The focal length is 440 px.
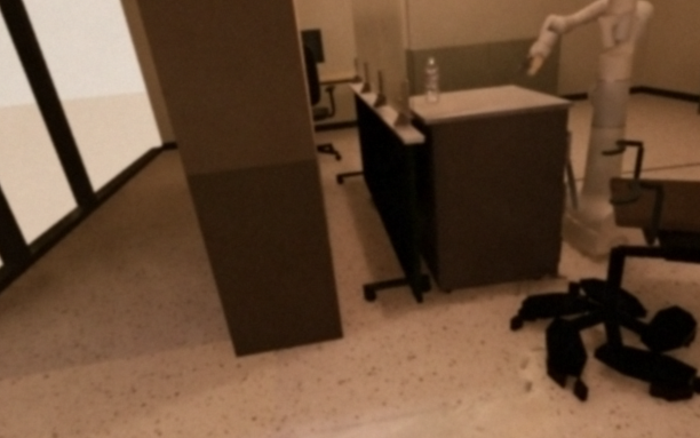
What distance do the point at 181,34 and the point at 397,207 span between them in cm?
122.4

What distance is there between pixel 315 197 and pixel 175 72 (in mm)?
599

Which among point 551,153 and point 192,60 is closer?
point 192,60

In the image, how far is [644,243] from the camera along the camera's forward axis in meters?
2.155

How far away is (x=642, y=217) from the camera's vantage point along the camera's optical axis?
4.952ft

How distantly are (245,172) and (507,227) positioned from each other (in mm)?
1120

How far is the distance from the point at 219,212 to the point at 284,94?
0.481m

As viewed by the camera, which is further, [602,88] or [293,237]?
[602,88]

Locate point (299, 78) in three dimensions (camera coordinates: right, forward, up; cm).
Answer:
(-16.5, 146.9, 46.2)

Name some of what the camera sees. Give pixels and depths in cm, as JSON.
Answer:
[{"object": "clear plastic water bottle", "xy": [434, 88], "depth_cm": 197.2}]

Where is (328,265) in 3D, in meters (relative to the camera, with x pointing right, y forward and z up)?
(-0.081, 1.750, -0.184)

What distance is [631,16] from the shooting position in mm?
1851

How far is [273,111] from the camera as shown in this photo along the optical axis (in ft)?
4.930

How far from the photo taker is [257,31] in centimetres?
140.4

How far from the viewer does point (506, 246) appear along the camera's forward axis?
1.932m

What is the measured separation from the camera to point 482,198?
1.846m

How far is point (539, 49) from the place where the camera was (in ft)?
6.657

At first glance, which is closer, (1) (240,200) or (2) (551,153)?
(1) (240,200)
